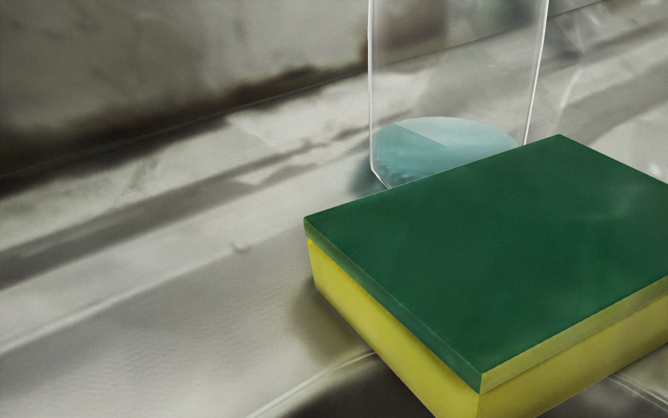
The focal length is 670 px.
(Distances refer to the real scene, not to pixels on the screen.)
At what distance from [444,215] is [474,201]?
14 mm

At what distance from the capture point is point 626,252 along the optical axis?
192 mm

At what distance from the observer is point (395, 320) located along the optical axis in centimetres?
17.9

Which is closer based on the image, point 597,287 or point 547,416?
point 597,287

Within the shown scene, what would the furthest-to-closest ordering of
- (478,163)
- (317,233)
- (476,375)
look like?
(478,163) > (317,233) > (476,375)

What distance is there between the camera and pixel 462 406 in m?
0.163

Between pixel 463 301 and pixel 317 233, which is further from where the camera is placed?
pixel 317 233

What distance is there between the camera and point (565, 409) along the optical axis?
0.203 metres

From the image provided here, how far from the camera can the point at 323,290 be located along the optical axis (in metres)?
0.219

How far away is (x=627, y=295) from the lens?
17.6cm

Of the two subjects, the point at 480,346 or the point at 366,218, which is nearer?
the point at 480,346

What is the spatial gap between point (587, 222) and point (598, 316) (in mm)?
44

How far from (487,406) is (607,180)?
4.20 inches

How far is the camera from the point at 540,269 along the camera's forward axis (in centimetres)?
18.5

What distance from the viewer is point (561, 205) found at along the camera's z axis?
215 millimetres

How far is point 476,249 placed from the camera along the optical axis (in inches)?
7.63

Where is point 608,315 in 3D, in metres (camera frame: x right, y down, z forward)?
(0.071, 0.027, 0.173)

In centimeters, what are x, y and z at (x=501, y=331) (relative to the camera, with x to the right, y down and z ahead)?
(4.1, 3.0, 16.3)

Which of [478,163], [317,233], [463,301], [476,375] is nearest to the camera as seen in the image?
[476,375]

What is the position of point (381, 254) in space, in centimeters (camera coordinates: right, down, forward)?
(1.4, 1.3, 19.2)

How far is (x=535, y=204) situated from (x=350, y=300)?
68 mm

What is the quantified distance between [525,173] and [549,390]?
85mm

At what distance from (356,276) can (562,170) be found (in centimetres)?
9.3
